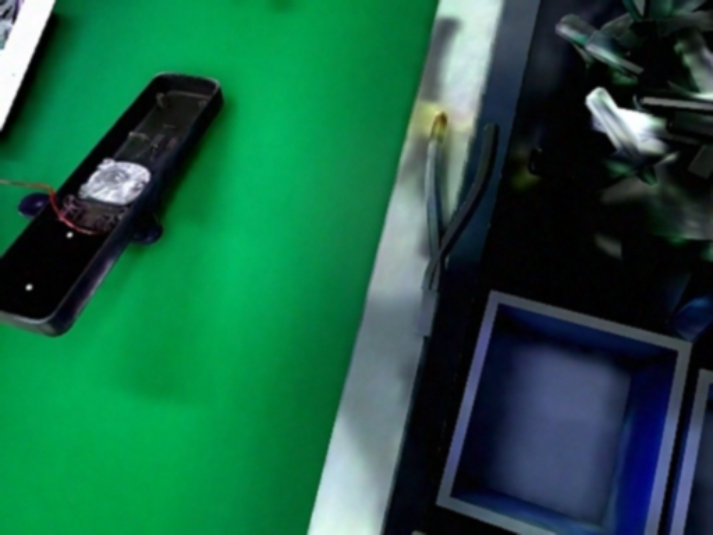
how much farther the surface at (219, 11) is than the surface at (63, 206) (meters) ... 0.101
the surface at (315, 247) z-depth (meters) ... 0.417
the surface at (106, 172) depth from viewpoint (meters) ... 0.393
